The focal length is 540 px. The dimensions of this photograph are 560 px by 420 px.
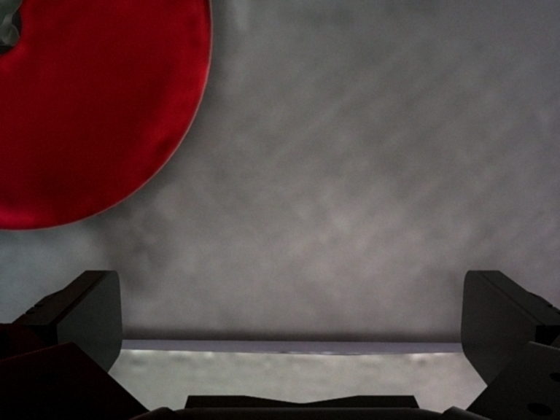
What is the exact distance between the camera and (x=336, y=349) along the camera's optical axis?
0.484ft

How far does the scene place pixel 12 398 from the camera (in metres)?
0.06

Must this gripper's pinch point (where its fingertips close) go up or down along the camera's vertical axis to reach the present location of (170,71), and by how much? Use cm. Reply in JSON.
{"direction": "up", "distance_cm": 5.4}

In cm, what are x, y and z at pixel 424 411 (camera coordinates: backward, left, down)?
(-6.8, -1.8, 2.6)

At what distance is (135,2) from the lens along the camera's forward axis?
0.12 metres

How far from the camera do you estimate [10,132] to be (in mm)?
124

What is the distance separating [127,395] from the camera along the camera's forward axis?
60 millimetres

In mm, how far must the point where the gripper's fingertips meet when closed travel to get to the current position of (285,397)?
30

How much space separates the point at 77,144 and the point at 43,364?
69 millimetres

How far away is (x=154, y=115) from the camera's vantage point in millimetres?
124

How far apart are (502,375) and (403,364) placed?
85mm

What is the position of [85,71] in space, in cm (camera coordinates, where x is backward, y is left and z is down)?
(-12.1, 4.4, -3.1)

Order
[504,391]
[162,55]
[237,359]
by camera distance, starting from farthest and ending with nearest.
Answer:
[237,359]
[162,55]
[504,391]

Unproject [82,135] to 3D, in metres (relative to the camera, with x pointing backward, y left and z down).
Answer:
(-0.125, 0.046, -0.017)

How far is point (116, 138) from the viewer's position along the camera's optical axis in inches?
4.92

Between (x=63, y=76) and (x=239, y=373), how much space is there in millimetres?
88

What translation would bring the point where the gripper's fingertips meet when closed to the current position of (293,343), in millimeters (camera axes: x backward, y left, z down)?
(-11, -1, 14)

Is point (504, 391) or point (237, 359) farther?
point (237, 359)

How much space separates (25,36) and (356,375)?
0.12 metres

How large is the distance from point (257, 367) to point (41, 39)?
0.10 meters

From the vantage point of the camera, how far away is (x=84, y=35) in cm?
11.9

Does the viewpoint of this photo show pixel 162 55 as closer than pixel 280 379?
Yes

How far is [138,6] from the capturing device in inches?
4.63

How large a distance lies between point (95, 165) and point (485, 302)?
0.10 metres

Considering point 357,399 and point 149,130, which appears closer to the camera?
point 357,399

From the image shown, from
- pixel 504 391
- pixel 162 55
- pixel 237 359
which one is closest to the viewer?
pixel 504 391

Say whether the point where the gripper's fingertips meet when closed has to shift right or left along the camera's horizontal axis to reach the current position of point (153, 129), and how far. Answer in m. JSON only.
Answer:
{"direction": "left", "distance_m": 0.032}
